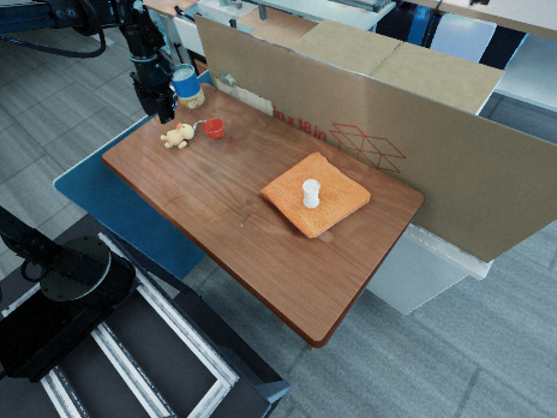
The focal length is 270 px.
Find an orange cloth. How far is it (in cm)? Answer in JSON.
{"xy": [351, 196], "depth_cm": 50.6}
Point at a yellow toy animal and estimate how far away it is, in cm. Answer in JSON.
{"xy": [181, 133], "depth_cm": 61.3}
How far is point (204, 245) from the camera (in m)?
0.490
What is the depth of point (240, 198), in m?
0.535
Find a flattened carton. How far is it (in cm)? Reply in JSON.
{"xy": [496, 167], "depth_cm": 38.3}
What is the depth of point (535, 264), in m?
1.098
